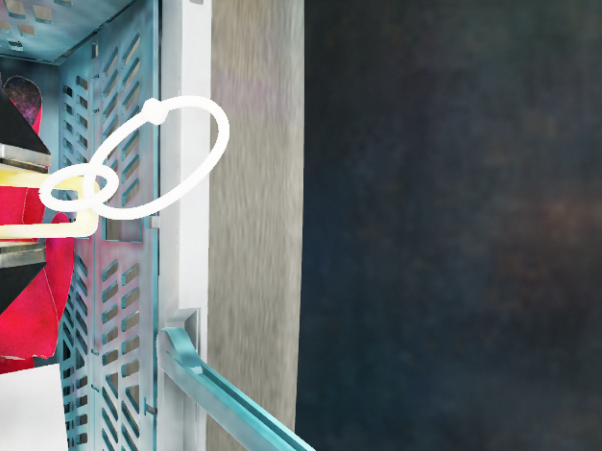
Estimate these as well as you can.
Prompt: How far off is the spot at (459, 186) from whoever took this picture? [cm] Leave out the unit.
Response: 28.9

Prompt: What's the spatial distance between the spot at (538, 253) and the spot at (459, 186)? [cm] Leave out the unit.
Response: 5.1

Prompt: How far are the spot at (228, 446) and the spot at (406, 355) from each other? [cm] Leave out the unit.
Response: 13.3

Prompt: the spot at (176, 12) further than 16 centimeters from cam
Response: yep

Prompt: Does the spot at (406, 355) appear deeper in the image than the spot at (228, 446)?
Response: nope

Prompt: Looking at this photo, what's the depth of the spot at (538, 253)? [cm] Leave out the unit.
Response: 25.4

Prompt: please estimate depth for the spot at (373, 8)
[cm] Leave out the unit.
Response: 34.0

